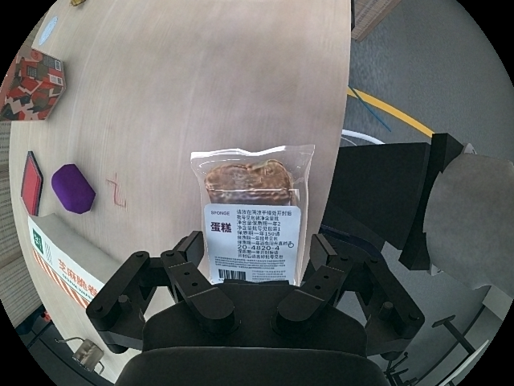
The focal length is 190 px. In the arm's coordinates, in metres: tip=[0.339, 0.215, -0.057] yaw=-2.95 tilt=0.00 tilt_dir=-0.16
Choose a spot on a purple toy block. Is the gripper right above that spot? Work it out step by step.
Purple toy block: at (82, 194)
Where the gripper would land: (257, 227)
Error right in the image ≈ -0.206 m
Error up in the image ≈ 0.031 m
Image right, in the arm's axes = (cos(yaw), sin(yaw)) = (cos(-2.95), sin(-2.95)) = (-0.982, -0.190)
Image up, in the arm's axes = (-sin(yaw), cos(yaw)) = (0.190, -0.982)
Move = error right × image right + error up × image up = -0.206 × (-0.982, -0.190) + 0.031 × (0.190, -0.982) = (0.208, 0.009) m
Goal = tip + move = (0.339, 0.215) + (0.208, 0.009) = (0.547, 0.224) m
Length of the move = √(0.208² + 0.009²) = 0.208 m
Lined up (within 0.02 m)? 0.208 ≥ 0.02, so no
